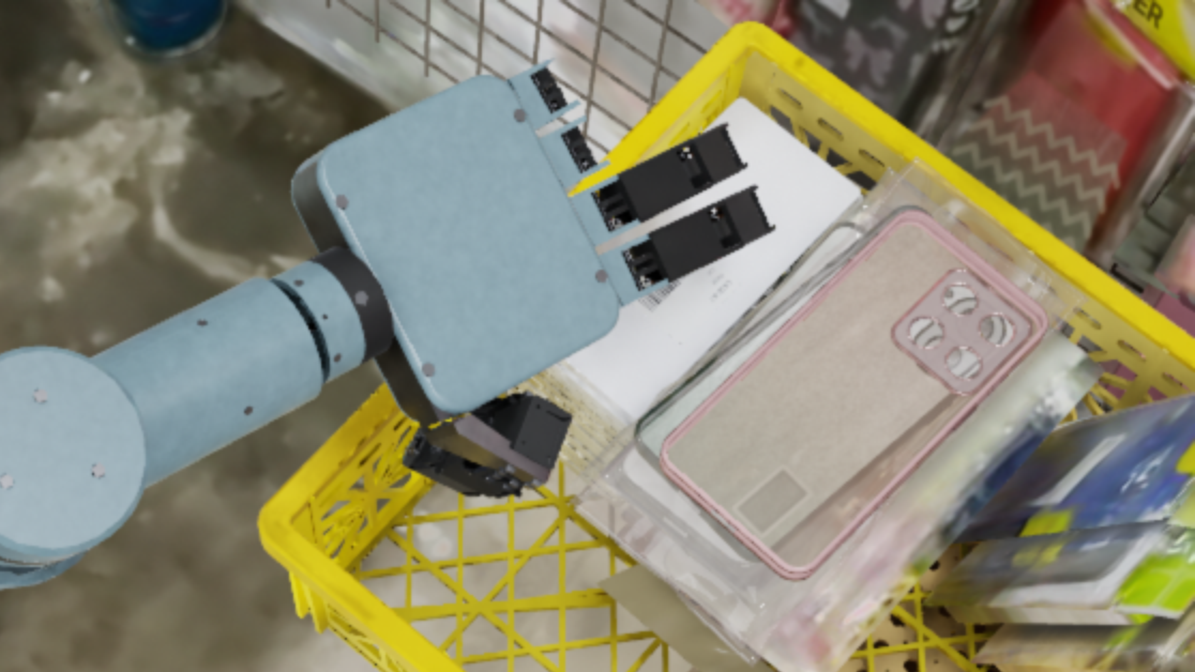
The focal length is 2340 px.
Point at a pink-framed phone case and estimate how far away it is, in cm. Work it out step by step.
Location: (851, 384)
Edges: (785, 323), (925, 461)
Span in the image = √((925 - 785)² + (461 - 323)²) = 197 px
Real span ≈ 8.4 cm
Depth = focal length · real span / span in the image = 2340 · 8.4 / 197 = 99.8 cm
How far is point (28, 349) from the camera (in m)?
0.690
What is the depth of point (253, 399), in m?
0.799
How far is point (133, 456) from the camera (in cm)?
69.7
